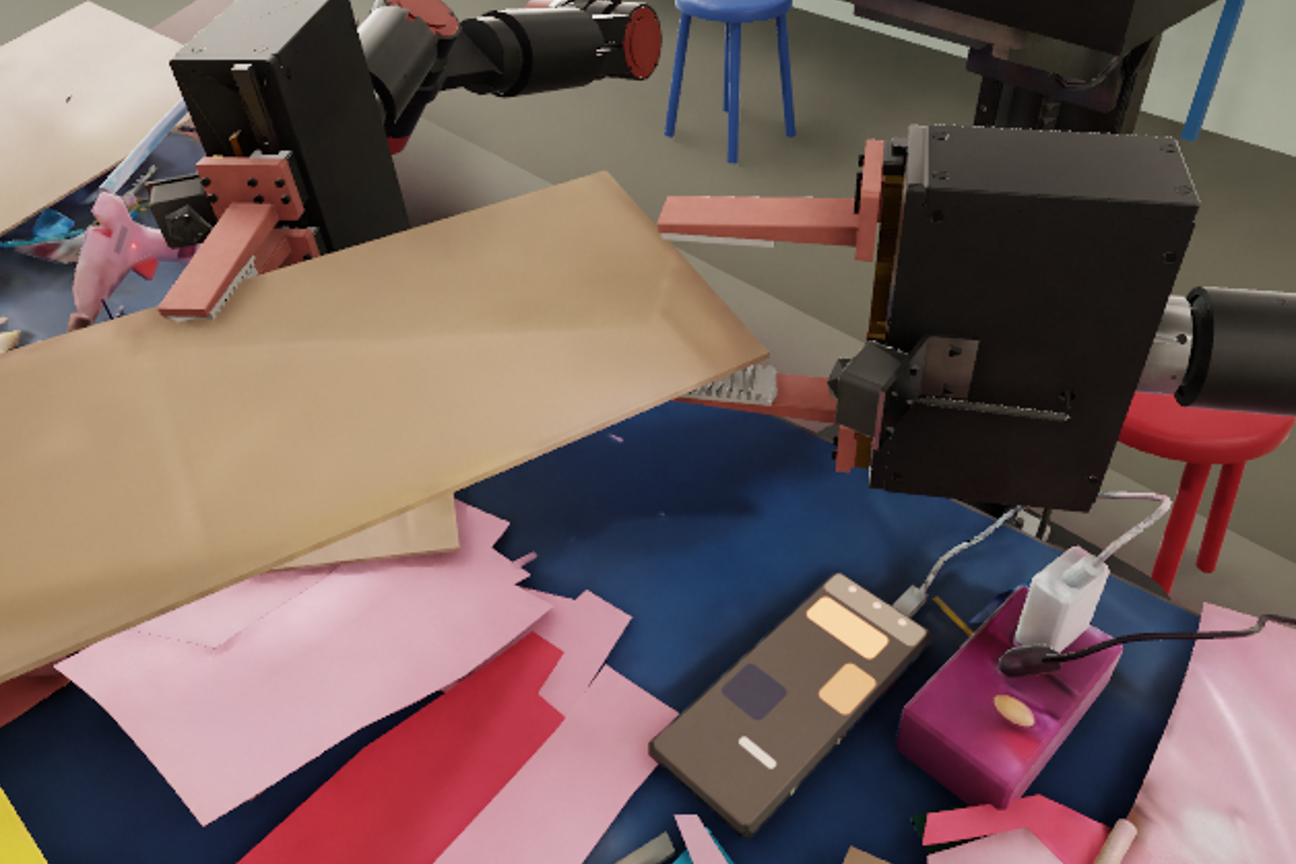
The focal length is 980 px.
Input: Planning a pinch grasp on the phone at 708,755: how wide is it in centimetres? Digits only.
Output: 6.8
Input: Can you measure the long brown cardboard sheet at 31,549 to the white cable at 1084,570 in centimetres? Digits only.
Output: 42.0
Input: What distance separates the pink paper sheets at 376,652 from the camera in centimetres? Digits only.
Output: 51.4
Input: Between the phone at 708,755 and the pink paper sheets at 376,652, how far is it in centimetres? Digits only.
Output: 18.1
